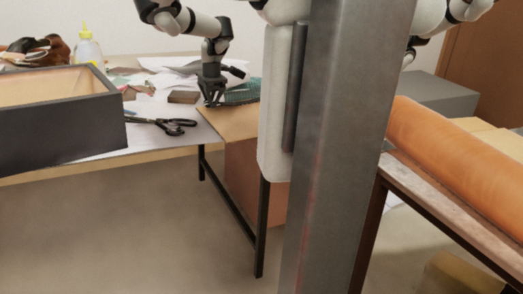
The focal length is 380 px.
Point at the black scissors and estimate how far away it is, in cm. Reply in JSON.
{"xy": [139, 120], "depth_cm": 109.7}
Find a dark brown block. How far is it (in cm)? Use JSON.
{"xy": [193, 96], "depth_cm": 124.3}
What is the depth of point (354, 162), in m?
0.545
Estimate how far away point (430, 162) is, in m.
0.883
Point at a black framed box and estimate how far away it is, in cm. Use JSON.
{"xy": [38, 125], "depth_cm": 81.5}
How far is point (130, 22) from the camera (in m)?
1.897
